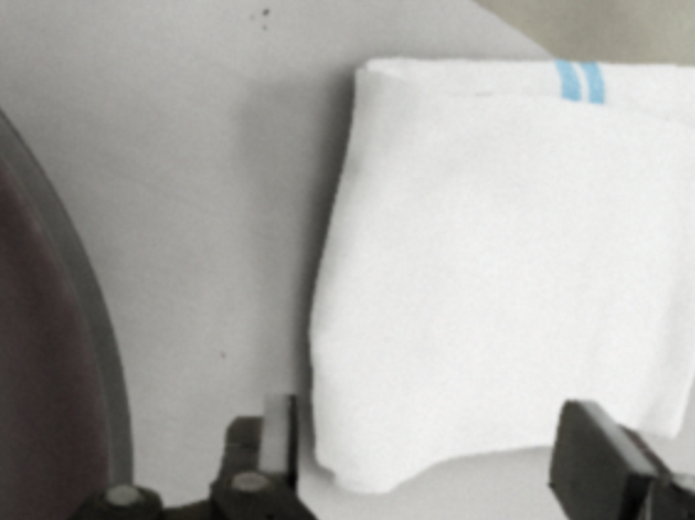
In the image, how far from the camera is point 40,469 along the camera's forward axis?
24.7cm

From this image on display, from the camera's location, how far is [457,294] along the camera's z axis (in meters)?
0.29

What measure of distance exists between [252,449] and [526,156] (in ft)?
0.58

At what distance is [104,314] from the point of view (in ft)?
0.66

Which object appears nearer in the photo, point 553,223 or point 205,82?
point 205,82

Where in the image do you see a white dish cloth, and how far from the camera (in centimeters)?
[447, 311], 28.6 centimeters

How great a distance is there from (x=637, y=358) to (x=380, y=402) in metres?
0.13

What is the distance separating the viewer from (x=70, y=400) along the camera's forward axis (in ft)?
0.76

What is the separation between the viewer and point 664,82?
12.65 inches

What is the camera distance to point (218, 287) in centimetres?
27.5

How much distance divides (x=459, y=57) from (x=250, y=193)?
0.09 m

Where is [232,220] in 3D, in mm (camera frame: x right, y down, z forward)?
(-39, -13, 272)

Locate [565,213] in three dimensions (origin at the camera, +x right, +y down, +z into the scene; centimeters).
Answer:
(8.3, -1.8, 30.0)

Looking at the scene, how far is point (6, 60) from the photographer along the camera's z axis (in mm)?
231

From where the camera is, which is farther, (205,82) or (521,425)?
(521,425)

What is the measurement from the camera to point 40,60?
0.23 meters

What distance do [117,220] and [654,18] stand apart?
146.2cm
